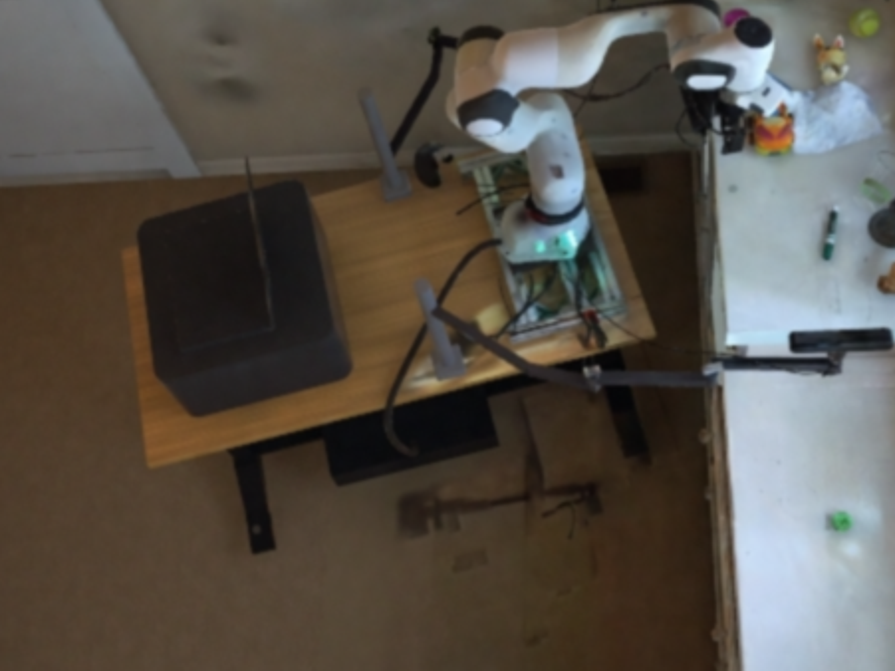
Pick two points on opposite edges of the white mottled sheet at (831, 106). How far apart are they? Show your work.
True span ≈ 14.1 cm
Edge pixels: (828, 85), (838, 146)
Span in pixels = √((838 - 828)² + (146 - 85)²) = 62 px
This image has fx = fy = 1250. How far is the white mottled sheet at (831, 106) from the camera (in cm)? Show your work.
Depth = focal length × true span / span in pixels = 1250 × 14.1 / 62 = 284.3 cm
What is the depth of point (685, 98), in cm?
237.5
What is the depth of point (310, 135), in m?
4.11
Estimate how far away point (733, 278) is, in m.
2.60
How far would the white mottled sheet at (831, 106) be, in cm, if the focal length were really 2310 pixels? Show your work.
Depth = focal length × true span / span in pixels = 2310 × 14.1 / 62 = 525.3 cm
